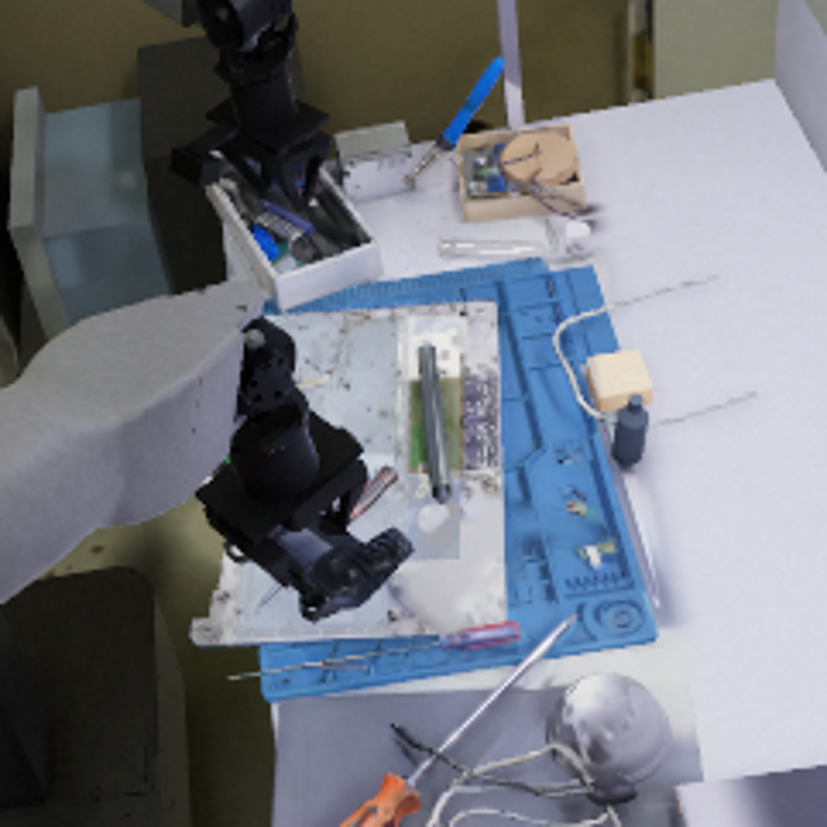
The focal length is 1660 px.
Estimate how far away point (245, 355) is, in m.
1.02
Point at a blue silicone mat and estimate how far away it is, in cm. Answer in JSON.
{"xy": [540, 537], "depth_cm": 132.0}
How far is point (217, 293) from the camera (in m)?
1.02
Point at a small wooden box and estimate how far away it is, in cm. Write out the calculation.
Location: (506, 183)
Edges: (460, 183), (579, 169)
Size in pixels = sqrt((579 - 460)**2 + (183 - 169)**2) = 120 px
Real size ~ 12.1 cm
Depth = focal length * real size / size in pixels = 1660 * 12.1 / 120 = 167.4 cm
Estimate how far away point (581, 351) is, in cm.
146.3
